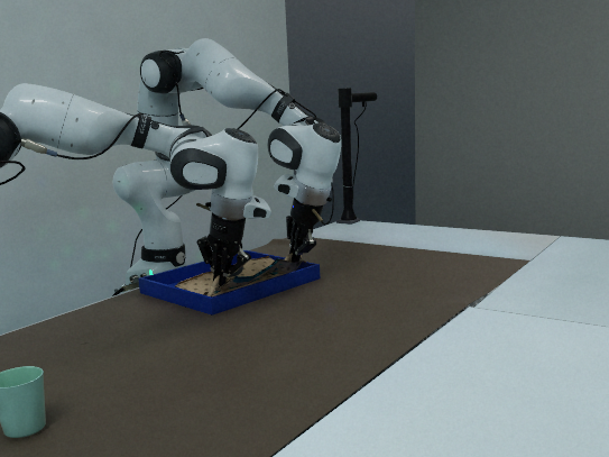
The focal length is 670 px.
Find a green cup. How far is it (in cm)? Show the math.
Location: (14, 389)
Endpoints: (12, 368), (33, 433)
Size in the image = sqrt((33 - 12)^2 + (433 - 368)^2) = 68 px
True size ≈ 10.6 cm
Distance = focal length * true size / size in the image = 670 * 10.6 / 68 = 104.4 cm
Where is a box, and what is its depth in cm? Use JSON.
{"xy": [163, 285], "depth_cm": 160.7}
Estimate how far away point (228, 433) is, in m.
0.975
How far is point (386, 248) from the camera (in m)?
2.045
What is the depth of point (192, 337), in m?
1.368
